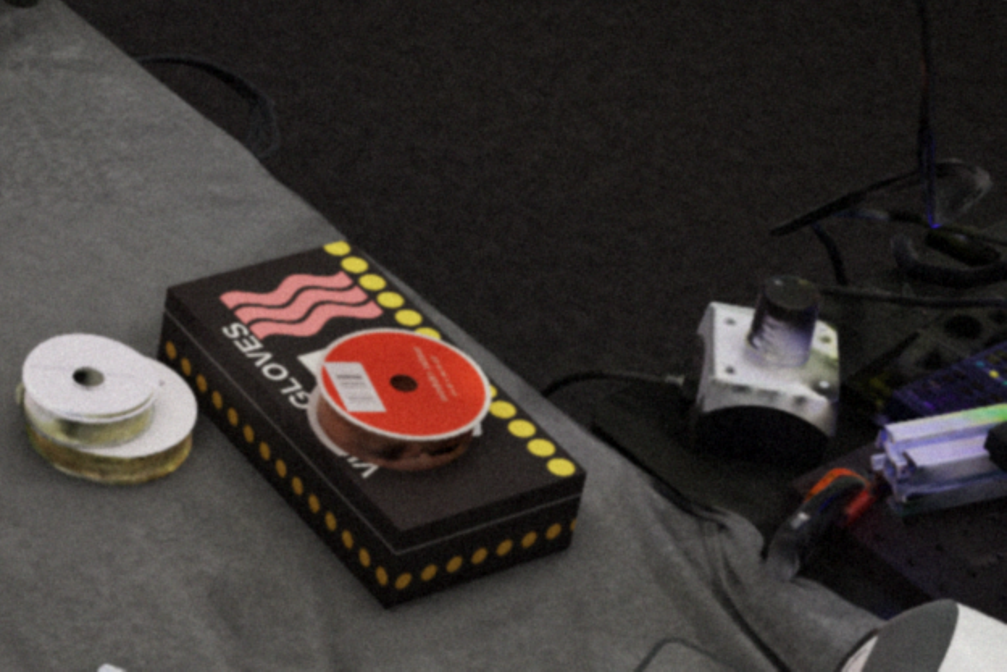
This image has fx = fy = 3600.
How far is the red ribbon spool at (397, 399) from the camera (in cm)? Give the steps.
Actual span ≈ 9.5 cm
Opposite edges: (316, 380), (482, 419)
Span in pixels = √((482 − 316)² + (419 − 380)²) = 171 px
Depth = focal length × actual span / span in pixels = 3600 × 9.5 / 171 = 200.0 cm
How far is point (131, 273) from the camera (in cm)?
220.0
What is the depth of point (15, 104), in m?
2.323
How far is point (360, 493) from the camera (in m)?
1.984
